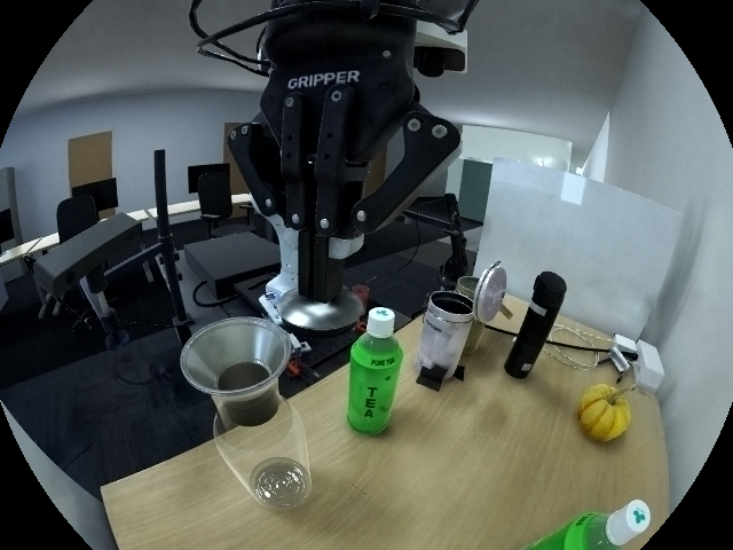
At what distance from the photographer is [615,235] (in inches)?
22.68

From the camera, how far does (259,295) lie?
792mm

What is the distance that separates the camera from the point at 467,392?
1.486 ft

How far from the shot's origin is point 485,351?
0.573 m

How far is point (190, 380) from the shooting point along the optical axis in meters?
0.131

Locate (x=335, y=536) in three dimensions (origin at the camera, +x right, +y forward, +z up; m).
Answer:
(-0.037, 0.207, -0.311)

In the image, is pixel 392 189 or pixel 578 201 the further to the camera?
pixel 578 201

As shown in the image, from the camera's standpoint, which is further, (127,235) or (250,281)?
(250,281)

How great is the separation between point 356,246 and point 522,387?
52.6 cm

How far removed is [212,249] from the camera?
3.450 ft

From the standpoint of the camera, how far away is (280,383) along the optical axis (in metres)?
0.562

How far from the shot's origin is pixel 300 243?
5.22 inches

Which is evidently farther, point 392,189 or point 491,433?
point 491,433

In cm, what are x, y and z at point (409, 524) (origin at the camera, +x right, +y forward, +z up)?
(5.4, 22.7, -31.1)

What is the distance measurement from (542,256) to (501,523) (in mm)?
809

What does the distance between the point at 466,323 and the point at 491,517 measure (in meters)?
0.317

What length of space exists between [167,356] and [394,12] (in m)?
2.051

